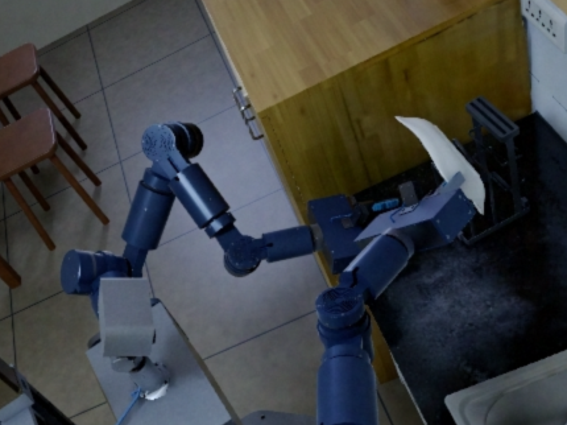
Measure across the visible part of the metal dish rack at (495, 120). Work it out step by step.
Physical size ≈ 25.1 cm
Edges: (487, 100), (494, 232)
Size in pixels = √((494 − 487)² + (232 − 100)²) = 132 px
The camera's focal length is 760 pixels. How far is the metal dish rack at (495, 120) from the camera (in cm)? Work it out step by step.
Depth = focal length × physical size / size in pixels = 760 × 25.1 / 132 = 144.5 cm
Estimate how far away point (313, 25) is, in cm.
154.0
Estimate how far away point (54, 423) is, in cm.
129.8
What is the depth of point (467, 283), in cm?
142.1
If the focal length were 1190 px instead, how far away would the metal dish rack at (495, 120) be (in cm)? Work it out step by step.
Depth = focal length × physical size / size in pixels = 1190 × 25.1 / 132 = 226.3 cm
